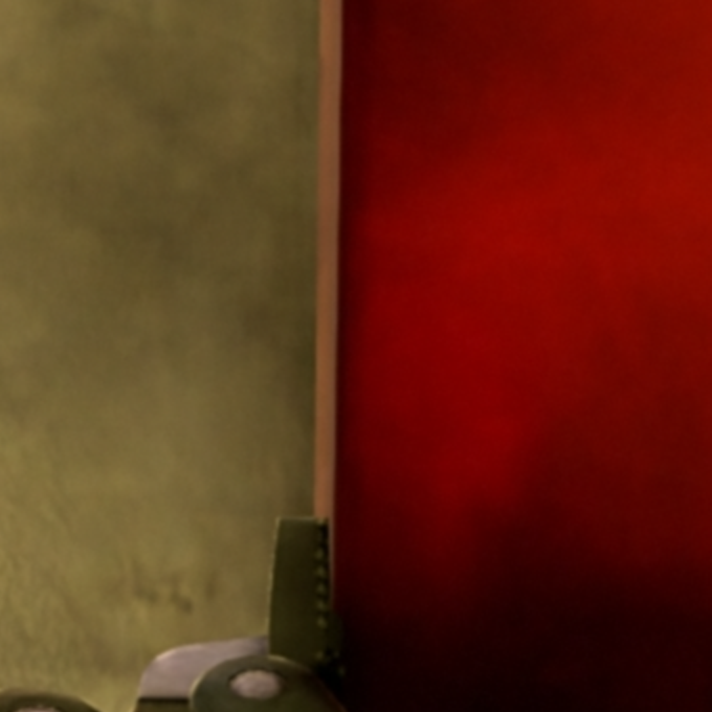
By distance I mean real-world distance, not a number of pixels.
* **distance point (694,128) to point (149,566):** 26.5 cm.
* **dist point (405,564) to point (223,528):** 22.8 cm.
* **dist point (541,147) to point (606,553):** 4.2 cm.
